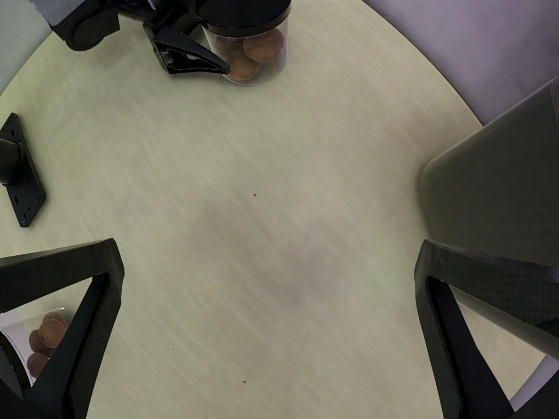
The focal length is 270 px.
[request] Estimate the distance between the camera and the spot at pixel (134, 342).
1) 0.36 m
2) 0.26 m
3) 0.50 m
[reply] 2) 0.26 m
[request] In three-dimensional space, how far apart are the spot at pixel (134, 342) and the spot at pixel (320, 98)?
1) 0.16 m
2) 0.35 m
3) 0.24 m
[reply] 2) 0.35 m
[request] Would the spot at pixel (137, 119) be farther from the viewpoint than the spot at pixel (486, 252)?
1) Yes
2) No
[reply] 1) Yes
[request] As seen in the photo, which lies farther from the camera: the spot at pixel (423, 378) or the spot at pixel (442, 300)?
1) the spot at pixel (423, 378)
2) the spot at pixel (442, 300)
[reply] 1) the spot at pixel (423, 378)
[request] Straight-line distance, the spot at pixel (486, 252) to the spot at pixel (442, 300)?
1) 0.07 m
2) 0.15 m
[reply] 2) 0.15 m
